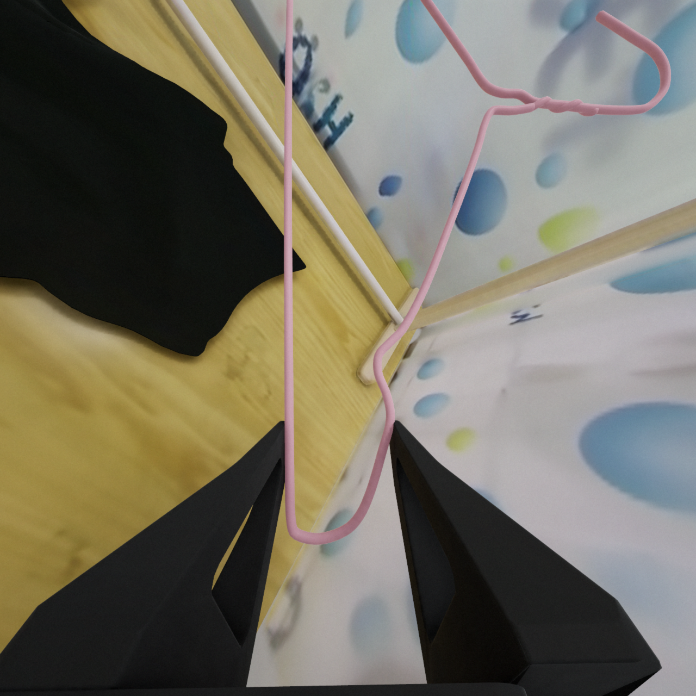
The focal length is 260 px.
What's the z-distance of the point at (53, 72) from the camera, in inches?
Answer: About 6.2 in
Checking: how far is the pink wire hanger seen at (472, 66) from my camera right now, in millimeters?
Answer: About 136 mm
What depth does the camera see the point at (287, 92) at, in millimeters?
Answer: About 130 mm
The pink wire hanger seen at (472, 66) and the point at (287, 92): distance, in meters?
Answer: About 0.099 m
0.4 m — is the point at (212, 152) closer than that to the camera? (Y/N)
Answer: Y
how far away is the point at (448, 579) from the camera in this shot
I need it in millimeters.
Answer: About 79 mm
